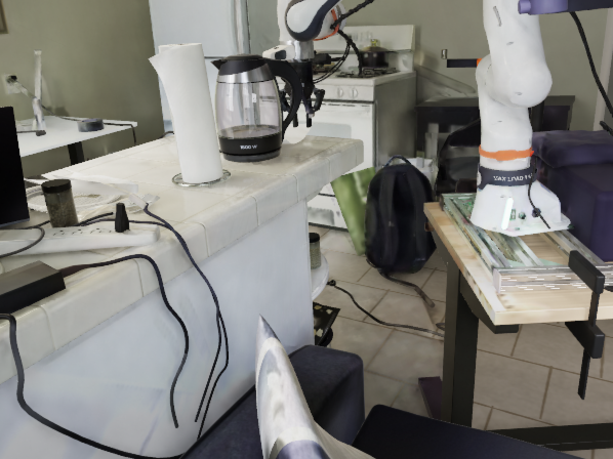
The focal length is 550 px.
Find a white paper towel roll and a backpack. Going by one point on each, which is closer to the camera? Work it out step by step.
White paper towel roll: at (195, 110), depth ≈ 112.1 cm
Backpack: at (386, 209), depth ≈ 258.4 cm
Compare the depths: 112.1 < 258.4
Answer: white paper towel roll
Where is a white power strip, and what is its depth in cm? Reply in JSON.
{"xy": [57, 236], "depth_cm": 85.3}
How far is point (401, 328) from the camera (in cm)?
230.3
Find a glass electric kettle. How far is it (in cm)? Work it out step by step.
Location: (247, 87)
Edges: (254, 54), (263, 154)
Size in pixels = √((263 − 254)² + (154 − 54)²) = 100 px
True size ≈ 23.2 cm
Depth = focal length × true size ÷ size in pixels = 550 × 23.2 ÷ 100 = 127.6 cm
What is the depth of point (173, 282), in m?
0.912
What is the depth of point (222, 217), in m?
0.981
